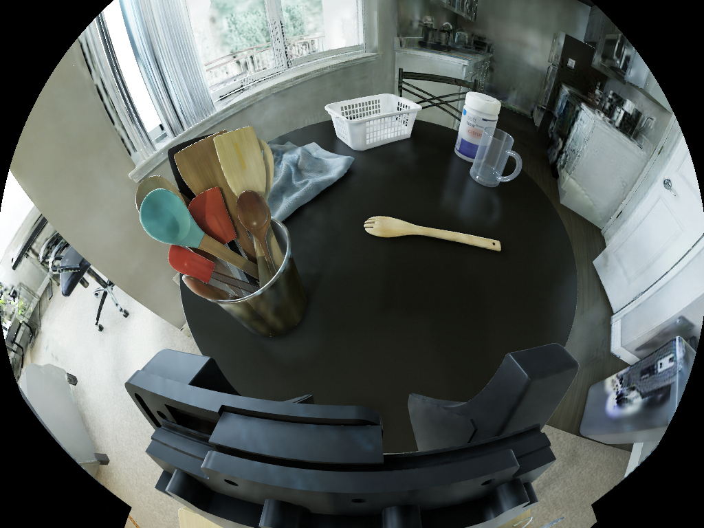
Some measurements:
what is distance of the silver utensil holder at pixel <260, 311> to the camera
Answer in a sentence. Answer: The camera is separated from the silver utensil holder at pixel <260, 311> by 30.2 cm.
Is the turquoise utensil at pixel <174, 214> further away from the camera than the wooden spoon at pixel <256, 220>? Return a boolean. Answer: False
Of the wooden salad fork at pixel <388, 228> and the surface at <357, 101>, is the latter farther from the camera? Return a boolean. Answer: True
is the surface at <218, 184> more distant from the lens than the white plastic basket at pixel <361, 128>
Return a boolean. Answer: False
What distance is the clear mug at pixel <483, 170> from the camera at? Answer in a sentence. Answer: Along the camera's viewing axis, the clear mug at pixel <483, 170> is 56.4 cm out.
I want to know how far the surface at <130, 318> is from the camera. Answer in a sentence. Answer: The surface at <130, 318> sits 120.8 cm from the camera.
